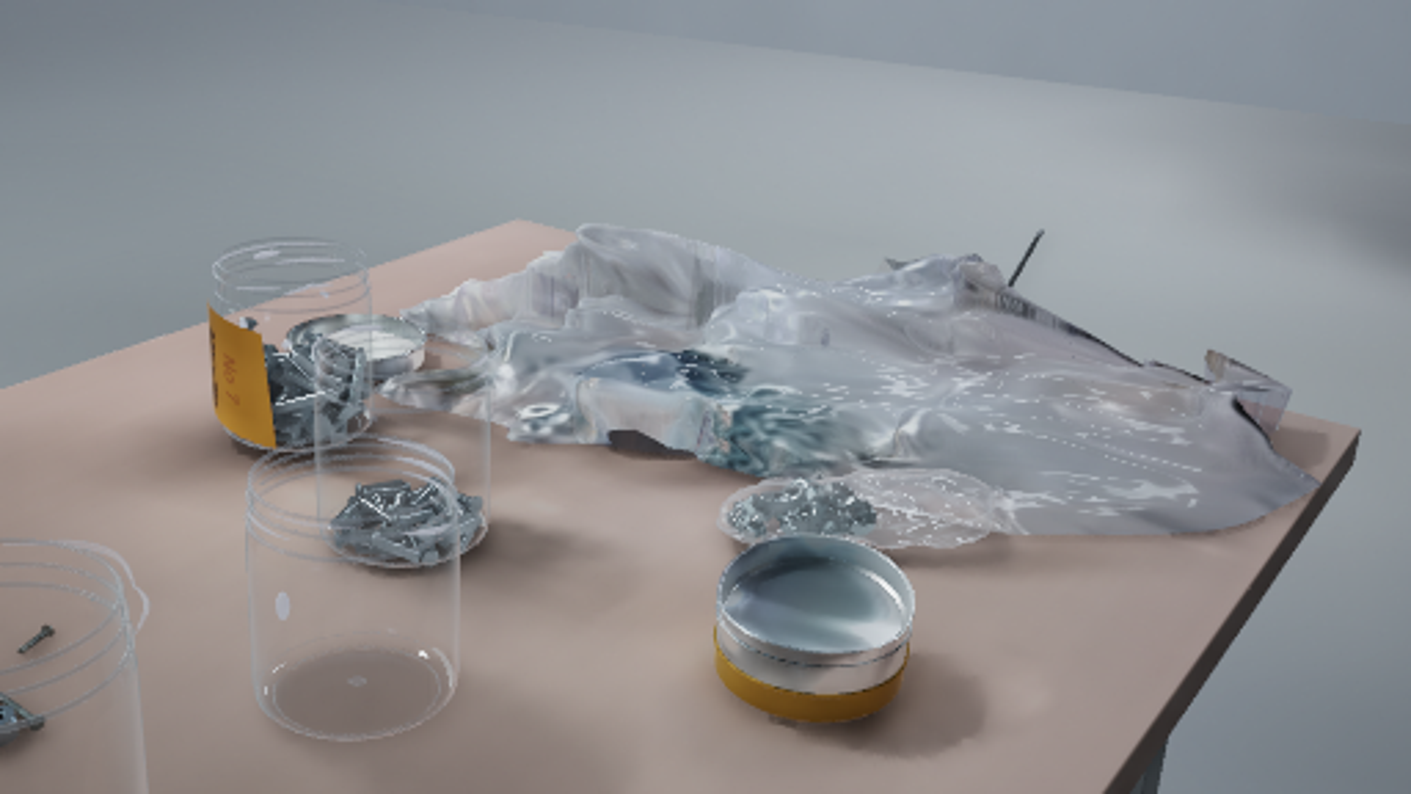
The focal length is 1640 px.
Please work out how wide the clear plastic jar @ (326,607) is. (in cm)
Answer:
8.0
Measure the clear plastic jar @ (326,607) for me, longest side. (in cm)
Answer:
12.3
